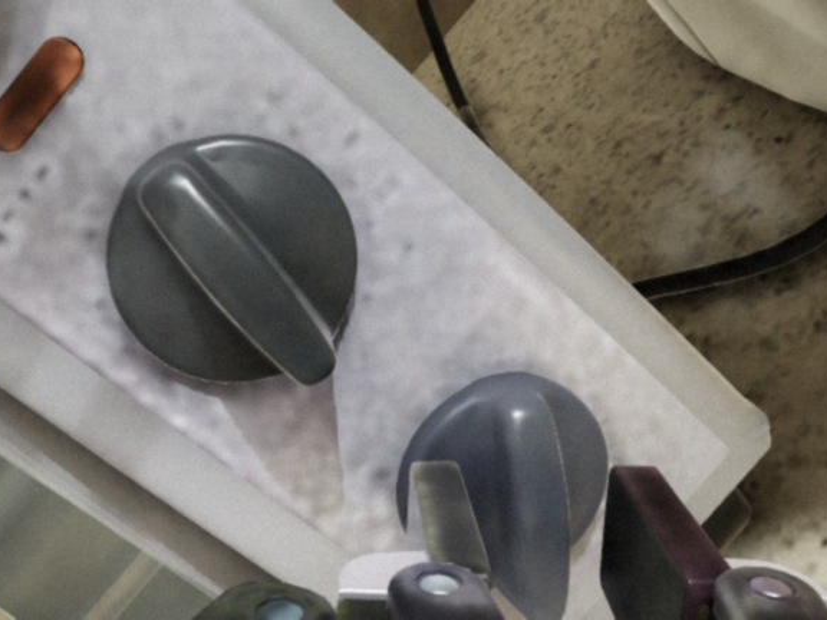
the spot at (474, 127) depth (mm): 417
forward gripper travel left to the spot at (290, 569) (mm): 9
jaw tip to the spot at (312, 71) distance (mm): 79
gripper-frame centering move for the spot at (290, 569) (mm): left by 39, then down by 13
